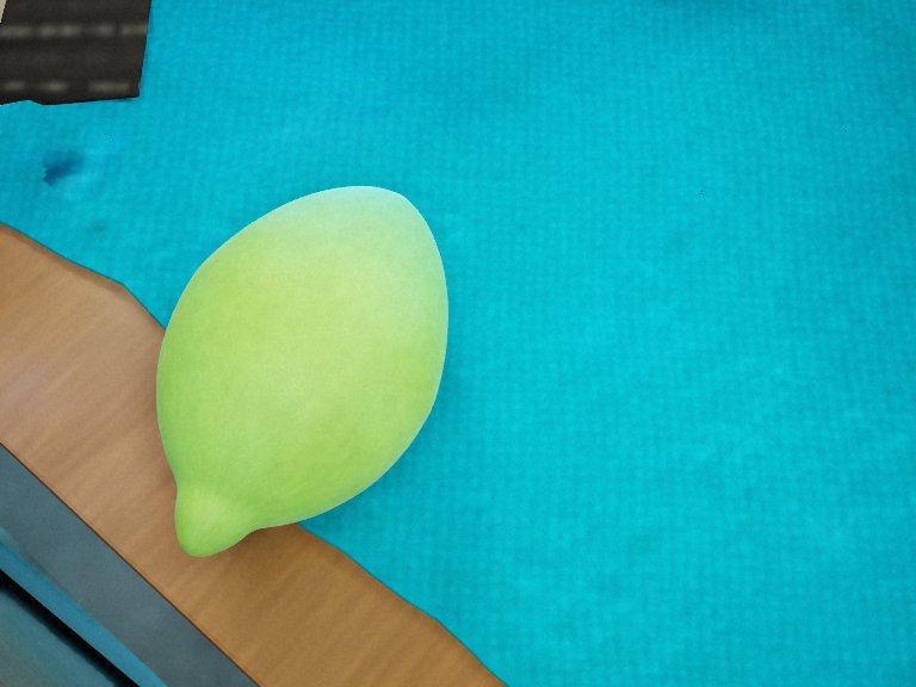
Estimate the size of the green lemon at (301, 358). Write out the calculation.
Physical size ≈ 5.1 cm
Edges: (157, 413), (448, 304)
Size in pixels = √((448 - 157)² + (413 - 304)²) = 311 px
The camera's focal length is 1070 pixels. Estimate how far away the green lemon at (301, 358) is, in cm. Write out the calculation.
Distance = focal length × physical size / size in pixels = 1070 × 5.1 / 311 = 17.5 cm
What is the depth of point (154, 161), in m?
0.232
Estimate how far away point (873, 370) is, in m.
0.220
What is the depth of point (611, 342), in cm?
21.9
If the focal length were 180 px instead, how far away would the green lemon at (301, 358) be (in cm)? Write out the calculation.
Distance = focal length × physical size / size in pixels = 180 × 5.1 / 311 = 3.0 cm
